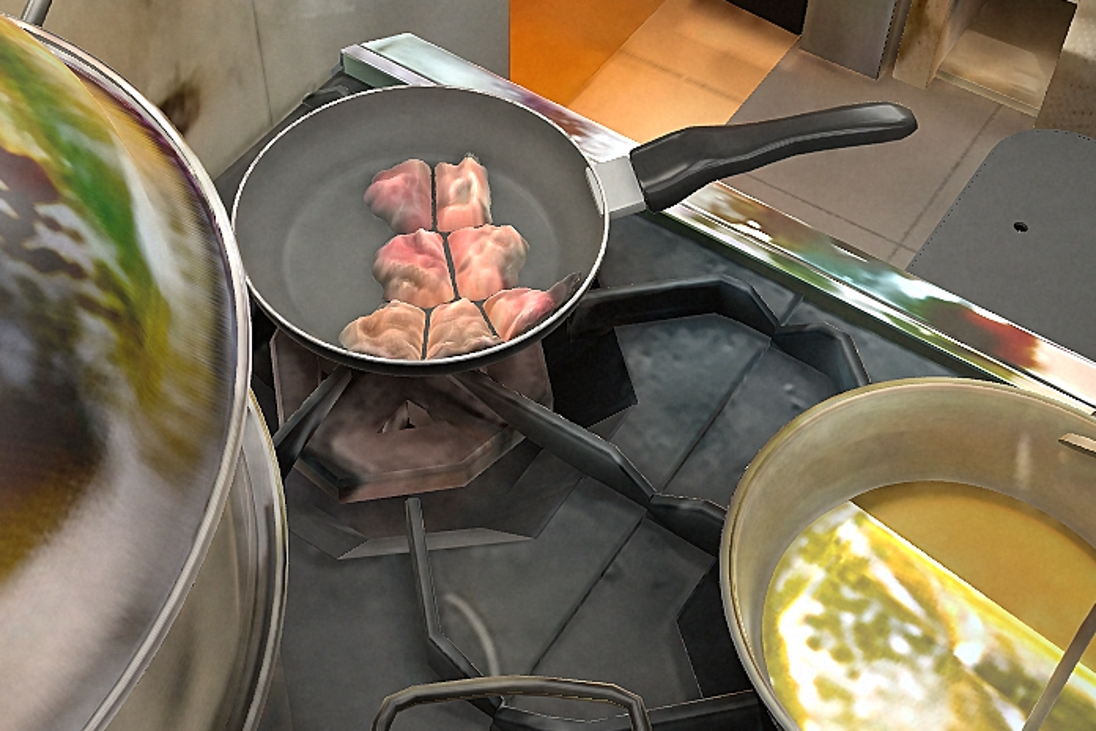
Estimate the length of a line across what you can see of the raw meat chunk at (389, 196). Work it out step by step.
Actual size ≈ 3.5 cm
Edges: (363, 197), (431, 195)
Size in the image = √((431 − 363)² + (197 − 195)²) = 68 px
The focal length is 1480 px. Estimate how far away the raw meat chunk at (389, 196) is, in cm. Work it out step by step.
Distance = focal length × actual size / size in the image = 1480 × 3.5 / 68 = 76.2 cm
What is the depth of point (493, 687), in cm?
48.0
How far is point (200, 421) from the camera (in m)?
0.358
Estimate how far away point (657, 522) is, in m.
0.669
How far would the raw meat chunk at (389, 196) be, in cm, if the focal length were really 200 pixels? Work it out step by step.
Distance = focal length × actual size / size in the image = 200 × 3.5 / 68 = 10.3 cm
